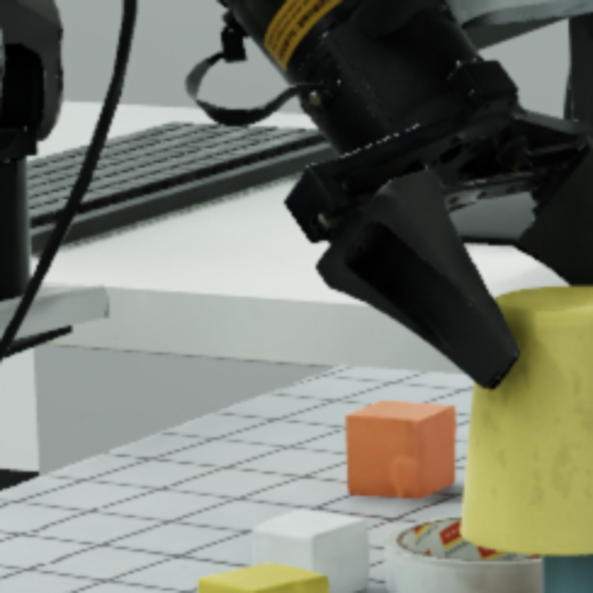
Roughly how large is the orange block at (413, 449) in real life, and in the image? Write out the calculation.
Physical span ≈ 4.6 cm
Edge pixels: (345, 449), (453, 449)
Apparent span = 453 - 345 = 108 px
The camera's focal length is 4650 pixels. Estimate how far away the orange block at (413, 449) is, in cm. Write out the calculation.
Depth = focal length * physical span / apparent span = 4650 * 4.6 / 108 = 198.1 cm
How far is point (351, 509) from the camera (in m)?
1.91
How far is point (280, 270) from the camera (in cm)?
238.9
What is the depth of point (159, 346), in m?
2.35
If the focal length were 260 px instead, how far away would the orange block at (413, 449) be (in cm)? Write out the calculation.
Depth = focal length * physical span / apparent span = 260 * 4.6 / 108 = 11.1 cm
